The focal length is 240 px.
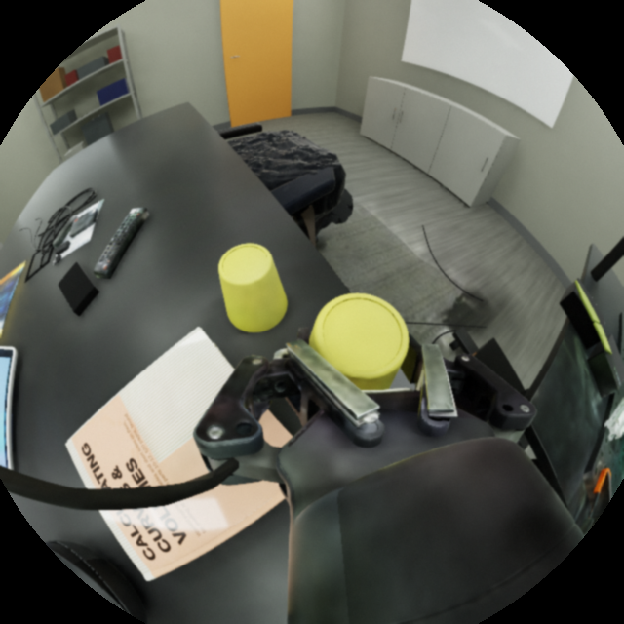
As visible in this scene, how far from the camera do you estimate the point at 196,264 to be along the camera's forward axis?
1.098 ft

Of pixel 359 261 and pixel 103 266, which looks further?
pixel 359 261

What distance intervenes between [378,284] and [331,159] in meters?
0.762

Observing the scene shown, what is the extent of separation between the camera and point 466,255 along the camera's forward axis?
4.639 ft

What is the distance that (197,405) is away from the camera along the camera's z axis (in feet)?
0.659

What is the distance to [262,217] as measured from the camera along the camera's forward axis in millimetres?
390

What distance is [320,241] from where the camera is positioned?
1.379m

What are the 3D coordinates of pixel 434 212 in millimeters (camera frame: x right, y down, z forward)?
(960, -784, 1634)

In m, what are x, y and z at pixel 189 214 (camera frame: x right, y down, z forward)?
(-0.231, -0.183, 0.395)

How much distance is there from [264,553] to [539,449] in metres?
0.294

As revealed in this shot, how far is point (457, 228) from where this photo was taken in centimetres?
156.0

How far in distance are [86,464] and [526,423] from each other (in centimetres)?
37.2

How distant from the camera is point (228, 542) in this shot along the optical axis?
162 millimetres

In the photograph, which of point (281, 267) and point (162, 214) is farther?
point (162, 214)

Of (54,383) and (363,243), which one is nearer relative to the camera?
(54,383)

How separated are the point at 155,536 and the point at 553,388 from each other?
0.429 m

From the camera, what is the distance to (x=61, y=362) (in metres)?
0.237

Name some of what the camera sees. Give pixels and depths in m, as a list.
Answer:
- black rectangular box [72,282]: 0.291 m
- white paper [87,235]: 0.376 m
- yellow cup [254,268]: 0.229 m
